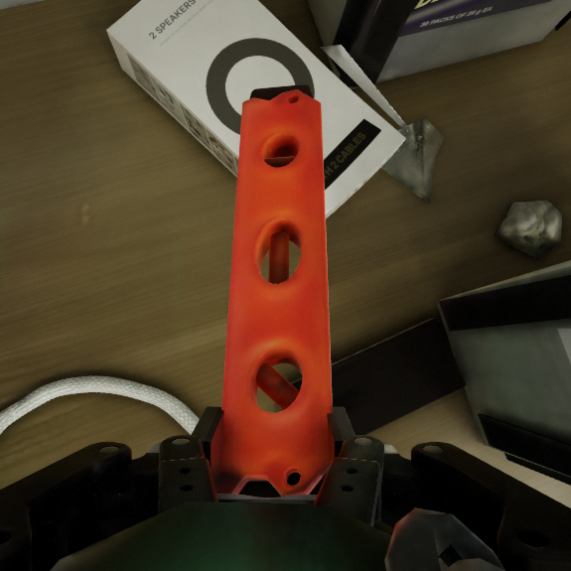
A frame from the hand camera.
[request] The point at (x=260, y=95) or the point at (x=297, y=24): which one is farther away from the camera?
A) the point at (x=297, y=24)
B) the point at (x=260, y=95)
[reply] A
[request] The point at (x=39, y=277) or the point at (x=408, y=494): which one is farther away from the camera?
A) the point at (x=408, y=494)
B) the point at (x=39, y=277)
[reply] B
[request] The point at (x=320, y=56) or the point at (x=409, y=8): which one is farther away from the camera?
A) the point at (x=409, y=8)
B) the point at (x=320, y=56)
[reply] B
